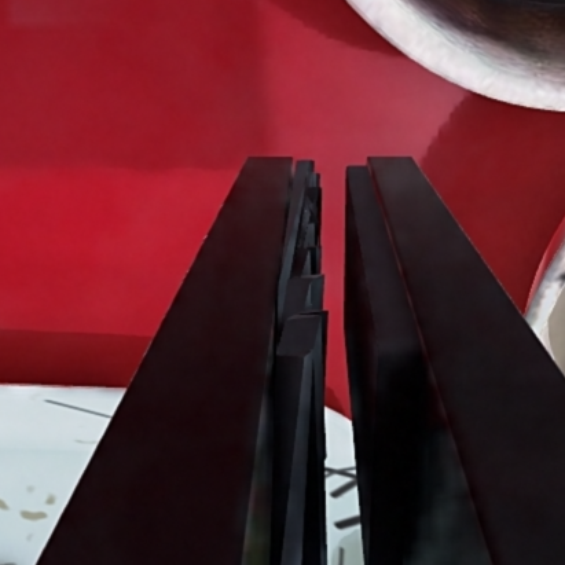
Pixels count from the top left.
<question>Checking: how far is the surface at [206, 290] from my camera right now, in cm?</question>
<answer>4</answer>
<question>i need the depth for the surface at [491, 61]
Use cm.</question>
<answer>10</answer>
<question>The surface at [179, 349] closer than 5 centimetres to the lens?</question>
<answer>Yes.</answer>
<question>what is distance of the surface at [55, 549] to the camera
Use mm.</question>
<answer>24</answer>
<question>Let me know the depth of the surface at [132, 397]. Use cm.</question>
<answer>3</answer>
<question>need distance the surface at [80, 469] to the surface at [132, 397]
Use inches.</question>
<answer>7</answer>
